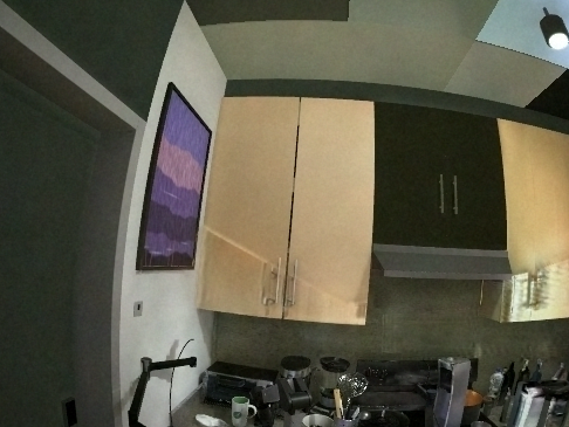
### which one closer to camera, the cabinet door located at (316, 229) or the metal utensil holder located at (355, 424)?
metal utensil holder

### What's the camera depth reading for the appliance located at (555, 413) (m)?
0.91

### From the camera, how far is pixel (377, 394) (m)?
1.51

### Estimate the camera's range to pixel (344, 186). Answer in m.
1.53

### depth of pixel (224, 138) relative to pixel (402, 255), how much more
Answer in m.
0.22

